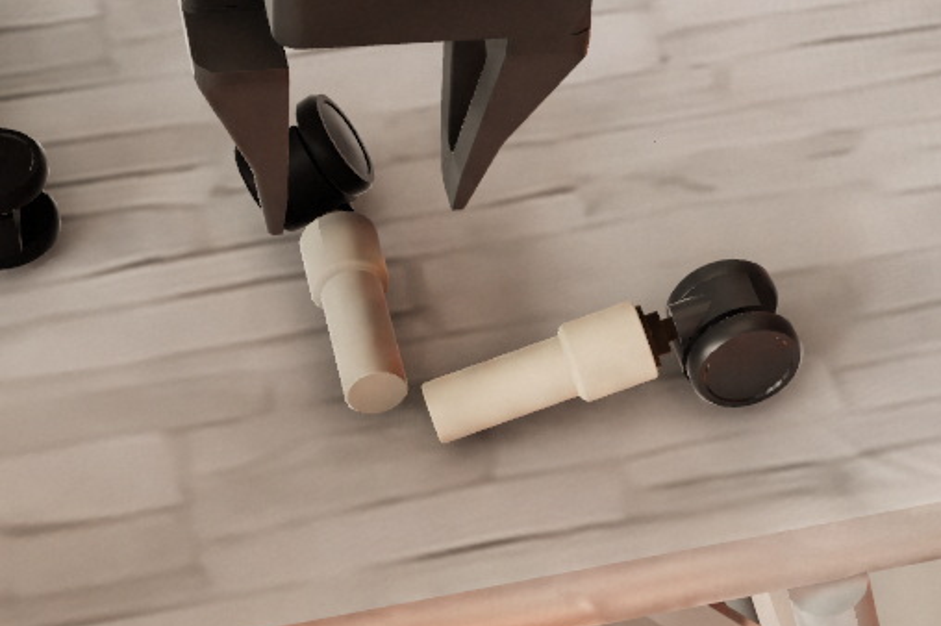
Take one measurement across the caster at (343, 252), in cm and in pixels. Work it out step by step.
Physical size: about 2.0 cm
Opposite edges: (304, 259), (381, 247)
Apparent size = sqrt((381 - 304)^2 + (259 - 247)^2) = 78 px
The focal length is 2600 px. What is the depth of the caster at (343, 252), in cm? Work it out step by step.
Depth = focal length * physical size / apparent size = 2600 * 2.0 / 78 = 66.7 cm
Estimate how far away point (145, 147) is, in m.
0.72
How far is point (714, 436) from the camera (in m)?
0.65
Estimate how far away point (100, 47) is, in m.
0.75
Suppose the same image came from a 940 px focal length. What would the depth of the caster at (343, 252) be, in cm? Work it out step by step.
Depth = focal length * physical size / apparent size = 940 * 2.0 / 78 = 24.1 cm
